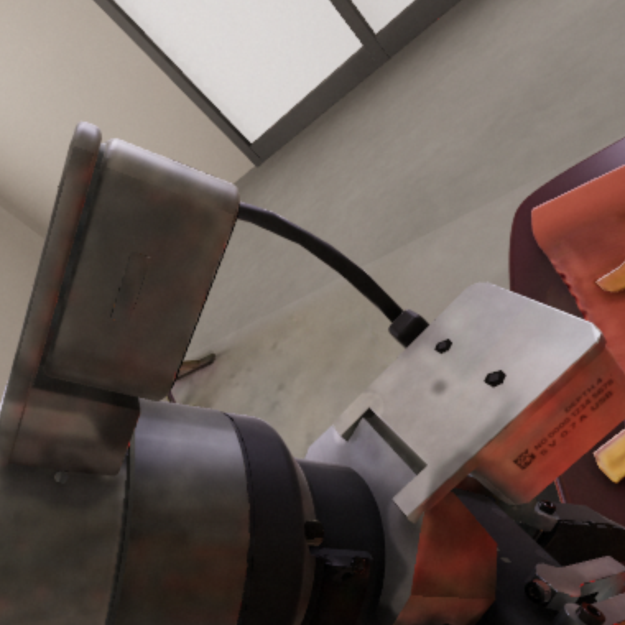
Tell me which of the surface at 56,278 and the surface at 259,407 is more distant from the lens.
surface at 259,407

Please identify which of the surface at 319,574 and the surface at 300,305 is nearest the camera.
surface at 319,574

Which is further off, the surface at 550,550 or the surface at 163,602?
surface at 550,550

Based on this photo, what's the distance between the surface at 56,278 and the surface at 300,305? Measure in cm. Number only.
140.9

Estimate the real-world distance between the surface at 163,602 and the surface at 319,574. Measure in cm. Number only.
4.0

How far into the scene is the surface at 282,323, counting from the camera? Measure in cm. Number only.
148.8

